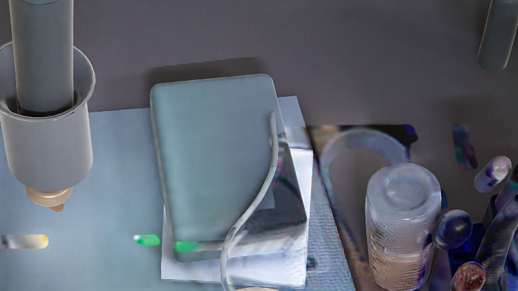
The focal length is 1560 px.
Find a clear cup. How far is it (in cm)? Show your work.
Location: (394, 213)
Edges: (366, 226), (433, 226)
Apparent span = 433 - 366 = 67 px
True span ~ 4.5 cm
Distance from the camera = focal length * true span / apparent span = 1560 * 4.5 / 67 = 104.8 cm
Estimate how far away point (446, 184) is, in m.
1.135
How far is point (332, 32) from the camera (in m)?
1.218
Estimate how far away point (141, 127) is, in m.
1.136
